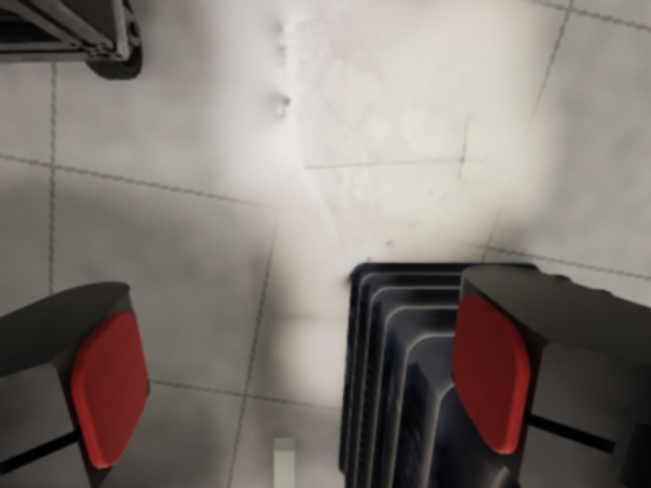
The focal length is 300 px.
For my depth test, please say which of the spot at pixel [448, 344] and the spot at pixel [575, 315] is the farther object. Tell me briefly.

Farther: the spot at pixel [448, 344]

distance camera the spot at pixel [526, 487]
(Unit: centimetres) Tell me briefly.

Depth: 7.3 cm.

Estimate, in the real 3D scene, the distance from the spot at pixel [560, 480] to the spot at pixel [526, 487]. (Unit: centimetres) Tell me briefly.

Approximately 0.7 cm.

